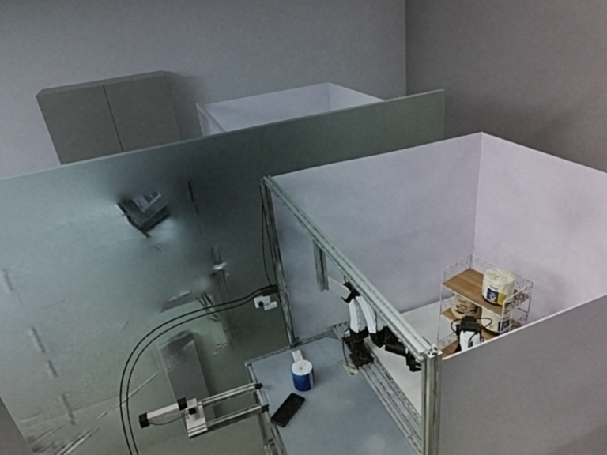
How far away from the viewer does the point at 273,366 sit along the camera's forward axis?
225.7cm

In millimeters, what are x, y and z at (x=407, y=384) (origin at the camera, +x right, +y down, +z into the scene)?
(469, 708, 2062)

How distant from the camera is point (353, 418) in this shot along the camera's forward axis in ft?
6.34

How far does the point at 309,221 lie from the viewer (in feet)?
4.92

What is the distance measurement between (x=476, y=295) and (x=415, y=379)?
1.612 ft

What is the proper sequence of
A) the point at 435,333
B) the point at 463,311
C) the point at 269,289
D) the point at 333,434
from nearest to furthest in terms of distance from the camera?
the point at 333,434, the point at 463,311, the point at 269,289, the point at 435,333

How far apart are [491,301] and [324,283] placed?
763mm

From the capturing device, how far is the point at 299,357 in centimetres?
226.1

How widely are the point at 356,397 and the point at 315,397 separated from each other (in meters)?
0.18

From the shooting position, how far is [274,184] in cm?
184.4

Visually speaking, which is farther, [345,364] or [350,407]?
[345,364]

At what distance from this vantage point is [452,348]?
7.248 ft

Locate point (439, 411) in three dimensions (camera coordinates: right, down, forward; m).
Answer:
(0.298, 0.404, 0.999)

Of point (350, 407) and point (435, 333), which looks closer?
point (350, 407)

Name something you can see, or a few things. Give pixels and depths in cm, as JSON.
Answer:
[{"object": "off-white cylinder", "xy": [496, 286], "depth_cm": 179.4}, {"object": "phone", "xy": [284, 414], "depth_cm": 197.7}, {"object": "toilet roll", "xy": [301, 366], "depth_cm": 209.3}, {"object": "shelf", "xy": [470, 277], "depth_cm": 202.5}]

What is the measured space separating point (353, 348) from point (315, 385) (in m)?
0.26

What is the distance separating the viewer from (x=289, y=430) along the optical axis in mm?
1916

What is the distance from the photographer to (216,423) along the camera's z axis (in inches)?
77.84
